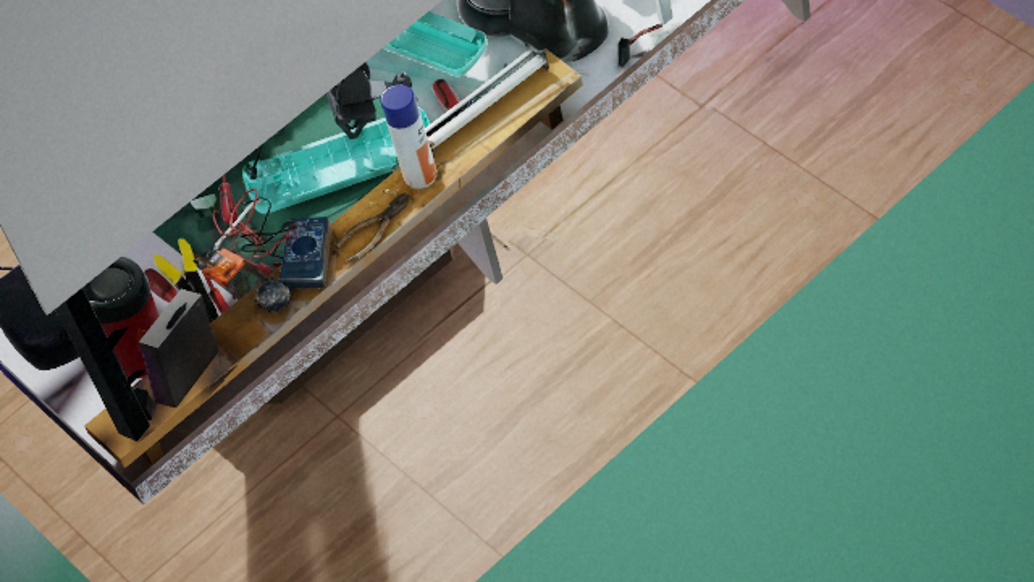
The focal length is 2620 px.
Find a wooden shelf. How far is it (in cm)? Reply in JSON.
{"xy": [538, 104], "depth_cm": 443.3}
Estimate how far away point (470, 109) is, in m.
4.413
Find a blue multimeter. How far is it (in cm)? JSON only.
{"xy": [306, 270], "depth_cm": 425.9}
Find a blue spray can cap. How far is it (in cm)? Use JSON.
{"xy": [403, 107], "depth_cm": 420.1}
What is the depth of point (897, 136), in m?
5.622
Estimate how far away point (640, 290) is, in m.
5.487
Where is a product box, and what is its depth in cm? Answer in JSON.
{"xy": [167, 350], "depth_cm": 408.8}
